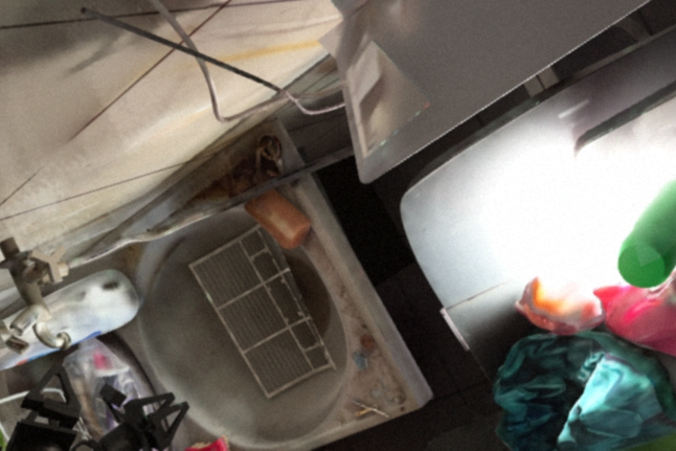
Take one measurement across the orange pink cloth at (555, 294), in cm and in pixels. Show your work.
Actual size ≈ 10.0 cm
Edge pixels: (524, 289), (602, 303)
Size in the image = √((602 − 524)² + (303 − 289)²) = 79 px
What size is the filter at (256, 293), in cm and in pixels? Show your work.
Actual size ≈ 29.3 cm
Edge pixels: (227, 243), (306, 377)
Size in the image = √((306 − 227)² + (377 − 243)²) = 156 px
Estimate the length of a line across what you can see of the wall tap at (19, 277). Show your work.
Actual size ≈ 15.3 cm
Edge pixels: (6, 238), (44, 345)
Size in the image = √((44 − 6)² + (345 − 238)²) = 114 px
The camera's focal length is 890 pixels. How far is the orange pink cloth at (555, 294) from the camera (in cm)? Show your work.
Depth = focal length × actual size ÷ size in the image = 890 × 10.0 ÷ 79 = 112.7 cm
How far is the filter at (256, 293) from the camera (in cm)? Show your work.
Depth = focal length × actual size ÷ size in the image = 890 × 29.3 ÷ 156 = 167.2 cm
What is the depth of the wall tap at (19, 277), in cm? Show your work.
Depth = focal length × actual size ÷ size in the image = 890 × 15.3 ÷ 114 = 119.4 cm
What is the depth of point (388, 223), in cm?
238.6
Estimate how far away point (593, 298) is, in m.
1.094
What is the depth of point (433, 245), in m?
1.202
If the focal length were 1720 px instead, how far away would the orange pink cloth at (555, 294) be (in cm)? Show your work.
Depth = focal length × actual size ÷ size in the image = 1720 × 10.0 ÷ 79 = 217.7 cm
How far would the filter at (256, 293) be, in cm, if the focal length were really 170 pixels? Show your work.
Depth = focal length × actual size ÷ size in the image = 170 × 29.3 ÷ 156 = 31.9 cm
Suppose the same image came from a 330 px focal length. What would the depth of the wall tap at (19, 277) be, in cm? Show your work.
Depth = focal length × actual size ÷ size in the image = 330 × 15.3 ÷ 114 = 44.3 cm
